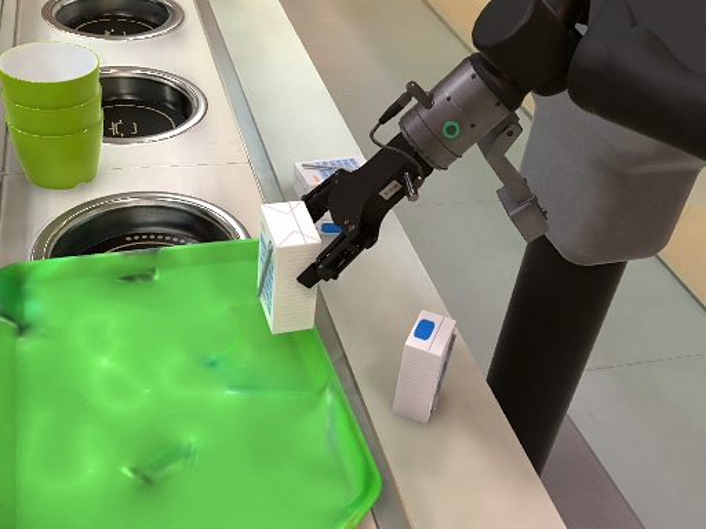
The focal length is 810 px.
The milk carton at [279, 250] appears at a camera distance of 67.5cm.
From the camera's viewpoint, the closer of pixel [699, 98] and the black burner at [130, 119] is pixel [699, 98].
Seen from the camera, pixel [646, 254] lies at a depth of 97.6cm.
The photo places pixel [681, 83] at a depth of 51.1cm.
